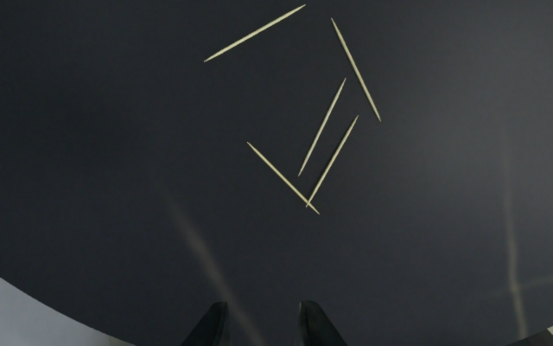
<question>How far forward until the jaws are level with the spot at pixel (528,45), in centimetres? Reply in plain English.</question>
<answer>Along the gripper's pointing direction, the spot at pixel (528,45) lies ahead of the fingertips by 13.7 cm.</answer>
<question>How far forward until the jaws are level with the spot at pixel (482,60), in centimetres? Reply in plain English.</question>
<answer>Along the gripper's pointing direction, the spot at pixel (482,60) lies ahead of the fingertips by 13.7 cm.</answer>
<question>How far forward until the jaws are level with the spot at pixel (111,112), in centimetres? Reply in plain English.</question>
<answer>Along the gripper's pointing direction, the spot at pixel (111,112) lies ahead of the fingertips by 14.7 cm.</answer>
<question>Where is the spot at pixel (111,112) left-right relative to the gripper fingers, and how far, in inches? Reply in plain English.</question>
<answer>Laterally, the spot at pixel (111,112) lies away from the gripper tips by 3.5 in left.</answer>
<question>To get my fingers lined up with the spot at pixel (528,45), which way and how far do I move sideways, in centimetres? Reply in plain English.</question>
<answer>Centering the tool tip on the spot at pixel (528,45) calls for a sideways translation of 13.9 cm right.</answer>
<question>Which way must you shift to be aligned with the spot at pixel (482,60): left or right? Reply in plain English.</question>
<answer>To center on the spot at pixel (482,60), the arm must translate right.</answer>
